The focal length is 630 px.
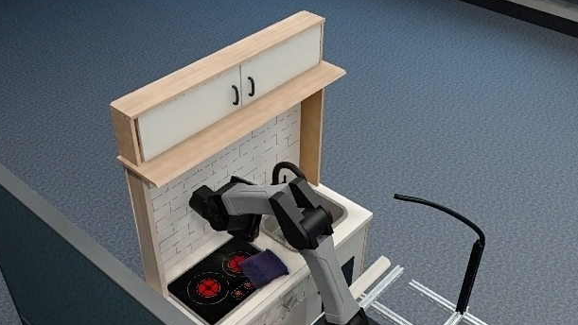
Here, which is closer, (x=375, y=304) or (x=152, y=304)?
(x=152, y=304)

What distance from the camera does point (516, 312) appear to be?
2336 mm

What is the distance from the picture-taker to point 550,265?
2524mm

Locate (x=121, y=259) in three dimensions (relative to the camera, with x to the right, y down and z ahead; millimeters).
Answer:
(-671, 388, 2522)

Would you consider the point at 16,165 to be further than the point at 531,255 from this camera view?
Yes

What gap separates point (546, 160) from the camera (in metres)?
3.07

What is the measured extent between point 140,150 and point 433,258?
154.8 cm

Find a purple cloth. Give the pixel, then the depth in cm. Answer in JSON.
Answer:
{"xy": [254, 265], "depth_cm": 165.5}

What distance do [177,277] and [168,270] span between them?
0.123 ft

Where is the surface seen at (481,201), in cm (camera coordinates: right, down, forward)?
(86.5, 17.6, 282.1)

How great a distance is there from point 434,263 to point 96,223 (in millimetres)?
1423

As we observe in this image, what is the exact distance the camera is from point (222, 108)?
1443 millimetres

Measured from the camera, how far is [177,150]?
53.62 inches

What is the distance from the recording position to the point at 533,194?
2866 millimetres

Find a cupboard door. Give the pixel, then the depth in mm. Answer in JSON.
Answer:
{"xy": [259, 83], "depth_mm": 1508}

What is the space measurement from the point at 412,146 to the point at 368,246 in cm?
74.8

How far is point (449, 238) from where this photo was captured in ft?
8.65

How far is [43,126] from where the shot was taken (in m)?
3.24

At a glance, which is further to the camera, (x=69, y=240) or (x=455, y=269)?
(x=455, y=269)
